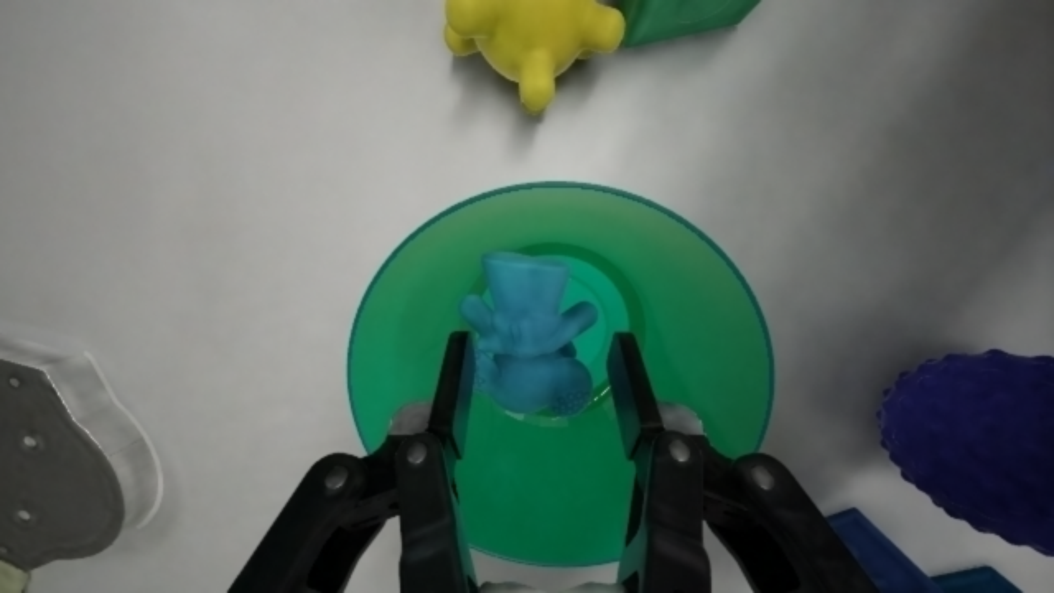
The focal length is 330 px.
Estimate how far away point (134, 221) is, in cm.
20.0
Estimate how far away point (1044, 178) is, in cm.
16.3
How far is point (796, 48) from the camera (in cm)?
15.7
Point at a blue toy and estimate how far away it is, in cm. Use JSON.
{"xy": [545, 335], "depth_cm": 16.0}
